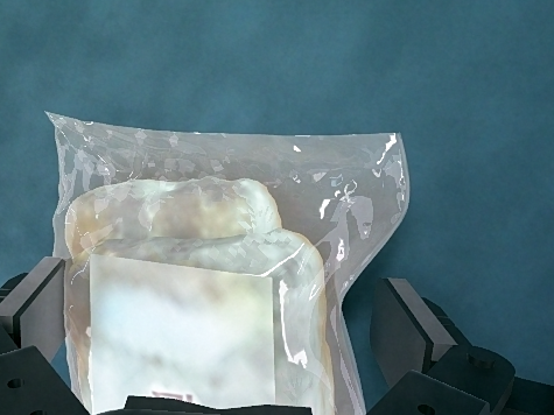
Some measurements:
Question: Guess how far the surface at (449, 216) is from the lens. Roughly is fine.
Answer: 0.15 meters

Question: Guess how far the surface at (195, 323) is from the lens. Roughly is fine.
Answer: 0.12 meters

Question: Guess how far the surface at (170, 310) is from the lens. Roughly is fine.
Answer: 0.12 meters

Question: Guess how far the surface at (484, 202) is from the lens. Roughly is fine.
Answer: 0.15 meters

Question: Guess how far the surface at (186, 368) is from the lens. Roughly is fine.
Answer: 0.12 meters

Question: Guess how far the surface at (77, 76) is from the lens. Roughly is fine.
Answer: 0.17 meters

